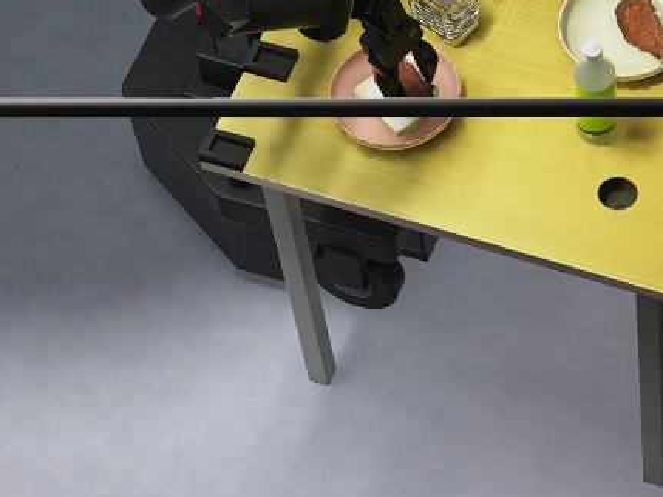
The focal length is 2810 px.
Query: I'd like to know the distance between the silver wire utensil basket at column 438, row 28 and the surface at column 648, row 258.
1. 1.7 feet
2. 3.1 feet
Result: 1. 1.7 feet
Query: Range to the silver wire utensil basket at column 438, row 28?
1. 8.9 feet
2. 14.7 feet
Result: 2. 14.7 feet
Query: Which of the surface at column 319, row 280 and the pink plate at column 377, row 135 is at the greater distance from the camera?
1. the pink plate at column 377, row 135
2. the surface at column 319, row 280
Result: 2. the surface at column 319, row 280
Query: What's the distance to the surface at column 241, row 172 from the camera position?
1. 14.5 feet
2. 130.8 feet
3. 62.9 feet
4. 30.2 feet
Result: 1. 14.5 feet
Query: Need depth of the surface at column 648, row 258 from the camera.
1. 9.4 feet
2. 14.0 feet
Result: 2. 14.0 feet
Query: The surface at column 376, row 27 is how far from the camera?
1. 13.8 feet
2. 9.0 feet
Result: 1. 13.8 feet
